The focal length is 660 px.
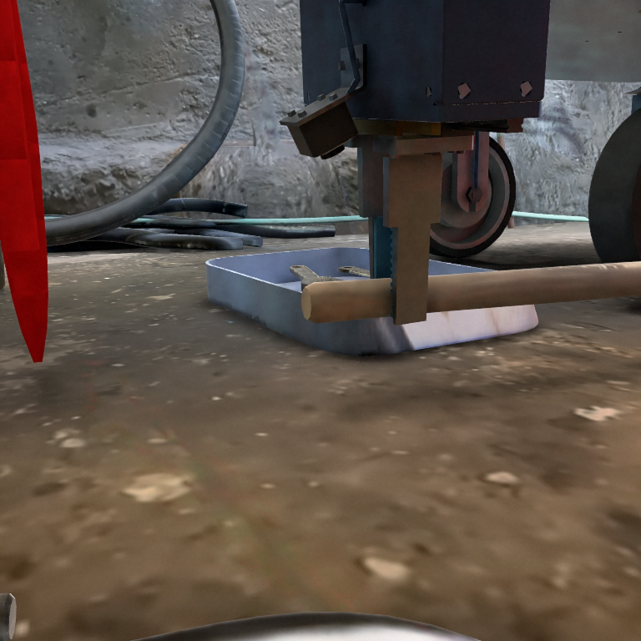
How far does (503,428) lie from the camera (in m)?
0.290

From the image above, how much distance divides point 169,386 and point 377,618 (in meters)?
0.253

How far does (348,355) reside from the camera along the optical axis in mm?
412

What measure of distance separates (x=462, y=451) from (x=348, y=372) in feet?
0.401

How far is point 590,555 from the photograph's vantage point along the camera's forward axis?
0.193 metres

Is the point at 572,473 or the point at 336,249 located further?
the point at 336,249

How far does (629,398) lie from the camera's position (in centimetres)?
32.5

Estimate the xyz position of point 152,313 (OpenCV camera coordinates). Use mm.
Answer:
(-146, -6, 570)

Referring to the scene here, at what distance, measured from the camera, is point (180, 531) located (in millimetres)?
212

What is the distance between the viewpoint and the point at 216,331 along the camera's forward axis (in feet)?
1.618

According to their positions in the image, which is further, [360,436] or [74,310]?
[74,310]

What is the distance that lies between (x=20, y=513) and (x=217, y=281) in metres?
0.371

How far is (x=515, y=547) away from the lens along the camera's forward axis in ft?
0.649

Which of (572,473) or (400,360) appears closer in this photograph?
(572,473)

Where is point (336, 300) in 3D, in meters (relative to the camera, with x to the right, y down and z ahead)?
(0.008, -0.009, 0.317)

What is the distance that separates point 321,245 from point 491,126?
2.826 ft

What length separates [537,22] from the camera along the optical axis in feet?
0.764
